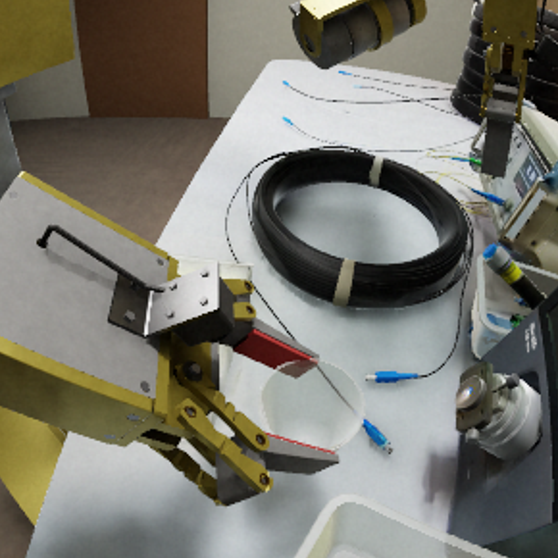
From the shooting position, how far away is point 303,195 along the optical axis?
645mm

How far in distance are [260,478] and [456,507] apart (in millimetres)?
232

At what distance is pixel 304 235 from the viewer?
0.571m

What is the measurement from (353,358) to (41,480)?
703 millimetres

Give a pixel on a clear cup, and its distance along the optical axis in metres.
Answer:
[335, 403], 0.279 metres

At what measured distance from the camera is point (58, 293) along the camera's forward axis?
14.7 centimetres

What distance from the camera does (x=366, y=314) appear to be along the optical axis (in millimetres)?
471

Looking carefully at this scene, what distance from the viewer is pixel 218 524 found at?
29.8 cm

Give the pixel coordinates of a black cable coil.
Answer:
(335, 281)

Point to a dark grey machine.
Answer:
(557,464)

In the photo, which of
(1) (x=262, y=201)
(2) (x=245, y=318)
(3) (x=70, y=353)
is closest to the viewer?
(3) (x=70, y=353)

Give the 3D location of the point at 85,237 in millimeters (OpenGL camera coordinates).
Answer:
(-86, 19, -175)

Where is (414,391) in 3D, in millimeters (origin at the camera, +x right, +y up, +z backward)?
(137, -113, -398)

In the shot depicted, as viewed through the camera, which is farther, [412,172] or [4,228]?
[412,172]

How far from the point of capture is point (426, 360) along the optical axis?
0.427 meters

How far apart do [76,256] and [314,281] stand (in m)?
0.327

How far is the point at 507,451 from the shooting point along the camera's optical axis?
0.267 m

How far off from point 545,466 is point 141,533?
31.1 cm

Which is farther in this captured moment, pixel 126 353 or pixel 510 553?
pixel 510 553

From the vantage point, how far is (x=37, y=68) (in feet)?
1.181
